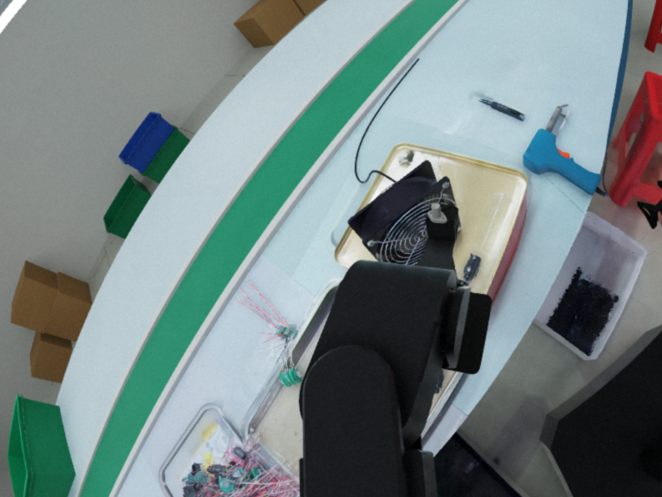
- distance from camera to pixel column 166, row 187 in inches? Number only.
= 40.4
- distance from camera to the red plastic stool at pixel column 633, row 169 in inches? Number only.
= 30.7
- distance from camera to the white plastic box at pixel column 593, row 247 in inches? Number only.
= 37.4
